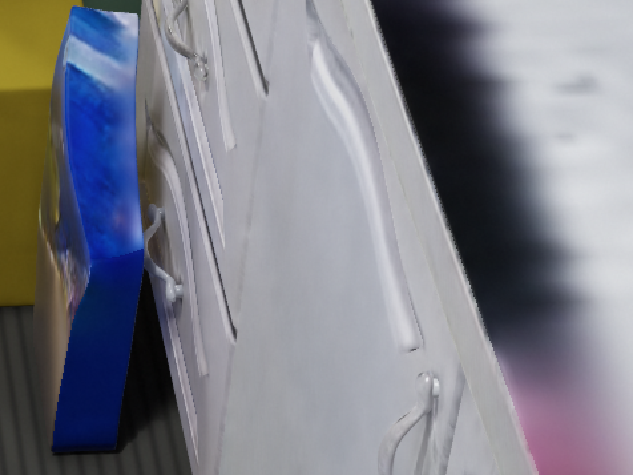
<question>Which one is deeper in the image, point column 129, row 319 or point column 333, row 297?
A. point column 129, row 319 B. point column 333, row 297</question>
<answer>A. point column 129, row 319</answer>
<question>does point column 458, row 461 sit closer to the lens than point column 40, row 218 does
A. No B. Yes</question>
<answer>B. Yes</answer>
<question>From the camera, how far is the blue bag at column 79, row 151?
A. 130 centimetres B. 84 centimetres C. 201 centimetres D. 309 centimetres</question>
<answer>C. 201 centimetres</answer>
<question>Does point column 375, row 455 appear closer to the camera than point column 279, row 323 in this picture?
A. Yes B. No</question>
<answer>A. Yes</answer>
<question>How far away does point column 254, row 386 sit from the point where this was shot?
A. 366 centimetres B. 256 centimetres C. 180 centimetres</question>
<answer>C. 180 centimetres</answer>
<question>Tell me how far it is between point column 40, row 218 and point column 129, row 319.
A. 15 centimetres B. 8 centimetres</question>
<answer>A. 15 centimetres</answer>
